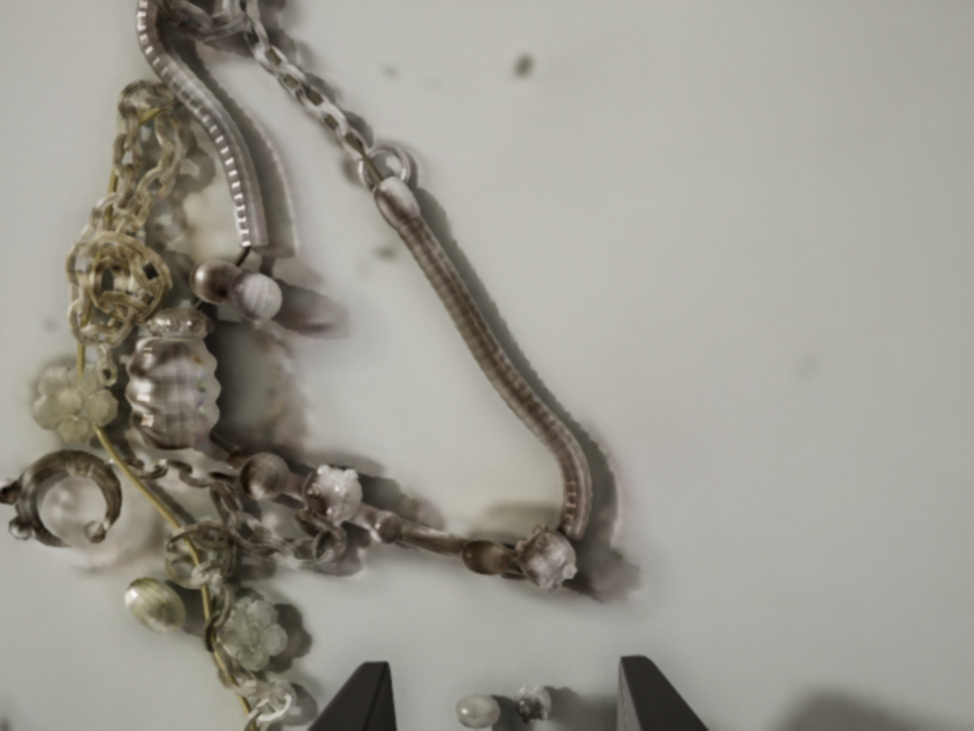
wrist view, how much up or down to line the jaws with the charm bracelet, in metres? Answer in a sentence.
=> The vertical component of the charm bracelet's offset from the gripper axis, in the wrist image, is 0.032 m up.
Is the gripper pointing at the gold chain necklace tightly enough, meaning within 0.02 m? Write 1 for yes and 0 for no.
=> 0
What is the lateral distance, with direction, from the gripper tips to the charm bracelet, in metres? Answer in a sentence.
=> The left/right displacement of the charm bracelet relative to the tool tip is 0.038 m to the left.
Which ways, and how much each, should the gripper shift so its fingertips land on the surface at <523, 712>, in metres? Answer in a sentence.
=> In the tool frame, the surface at <523, 712> is offset from the fingertips by 0.002 m to the right, 0.008 m down and 0.006 m forward.
